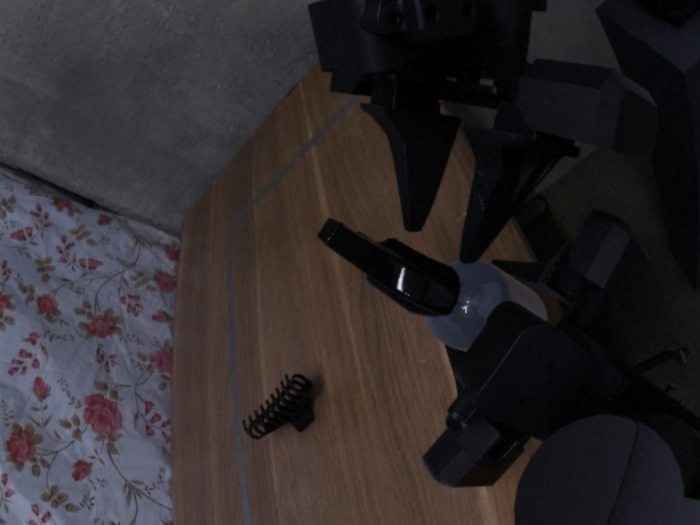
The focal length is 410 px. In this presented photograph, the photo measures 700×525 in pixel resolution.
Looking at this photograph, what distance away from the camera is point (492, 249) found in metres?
0.36

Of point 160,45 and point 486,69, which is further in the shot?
point 160,45

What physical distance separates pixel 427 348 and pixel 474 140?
26.3cm

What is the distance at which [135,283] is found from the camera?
34.28 inches

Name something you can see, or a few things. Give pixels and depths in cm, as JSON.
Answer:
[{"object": "black hair clip", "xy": [300, 416], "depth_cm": 46.6}]

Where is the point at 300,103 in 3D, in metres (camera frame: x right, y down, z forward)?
(-0.096, -0.314, 0.758)

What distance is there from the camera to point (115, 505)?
1.880 feet

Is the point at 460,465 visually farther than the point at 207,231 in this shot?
No

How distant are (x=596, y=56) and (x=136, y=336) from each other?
1339mm

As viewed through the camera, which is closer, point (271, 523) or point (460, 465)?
point (460, 465)

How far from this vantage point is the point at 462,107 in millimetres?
937

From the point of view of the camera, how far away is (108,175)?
0.90 m

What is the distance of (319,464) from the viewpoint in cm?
43.1

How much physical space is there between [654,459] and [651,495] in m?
0.01

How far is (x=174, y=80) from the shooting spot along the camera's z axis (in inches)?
29.24

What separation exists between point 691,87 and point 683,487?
1.227 feet

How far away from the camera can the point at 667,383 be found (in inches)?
31.74

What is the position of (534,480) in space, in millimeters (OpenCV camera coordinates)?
(60, 72, 111)
